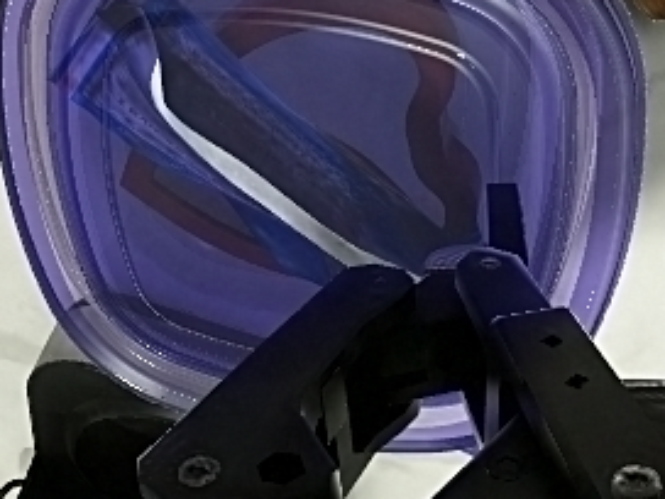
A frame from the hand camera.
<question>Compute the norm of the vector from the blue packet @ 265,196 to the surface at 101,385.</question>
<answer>15.1 cm</answer>
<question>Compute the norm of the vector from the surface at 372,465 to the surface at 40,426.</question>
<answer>16.5 cm</answer>
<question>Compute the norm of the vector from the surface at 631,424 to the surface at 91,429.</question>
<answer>27.8 cm</answer>
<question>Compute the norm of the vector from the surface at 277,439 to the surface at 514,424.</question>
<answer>2.9 cm</answer>
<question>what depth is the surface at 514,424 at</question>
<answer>8.8 cm</answer>
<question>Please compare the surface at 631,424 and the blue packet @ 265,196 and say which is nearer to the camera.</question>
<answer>The surface at 631,424</answer>
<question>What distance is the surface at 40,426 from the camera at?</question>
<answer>31.6 cm</answer>
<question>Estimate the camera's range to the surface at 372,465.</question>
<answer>36.9 cm</answer>
